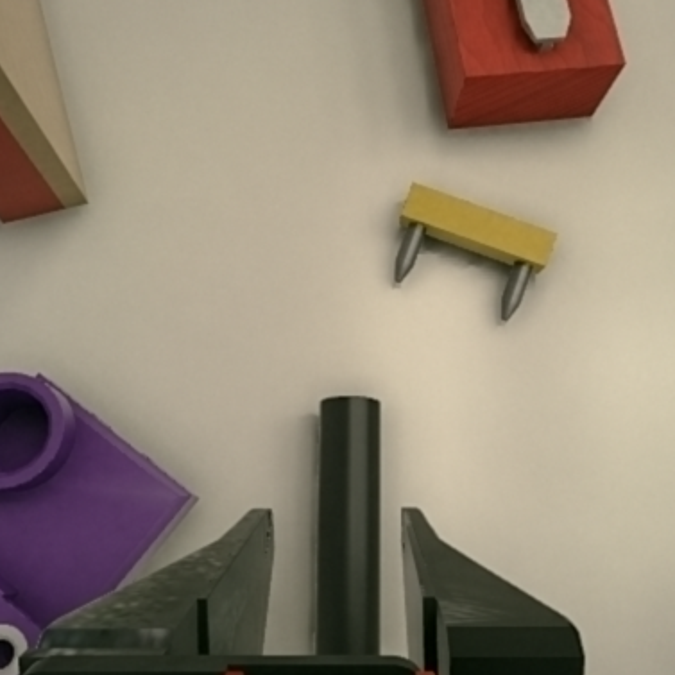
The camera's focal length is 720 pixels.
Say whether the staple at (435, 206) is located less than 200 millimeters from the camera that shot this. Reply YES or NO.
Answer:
NO
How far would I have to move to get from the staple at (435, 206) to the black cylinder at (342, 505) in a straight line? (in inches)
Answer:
4.3 inches
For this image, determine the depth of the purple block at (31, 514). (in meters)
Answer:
0.214 meters
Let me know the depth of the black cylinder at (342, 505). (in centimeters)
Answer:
21.5 centimeters
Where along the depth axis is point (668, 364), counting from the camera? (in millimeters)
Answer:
252 millimeters
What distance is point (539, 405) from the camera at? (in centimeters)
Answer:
24.6 centimeters
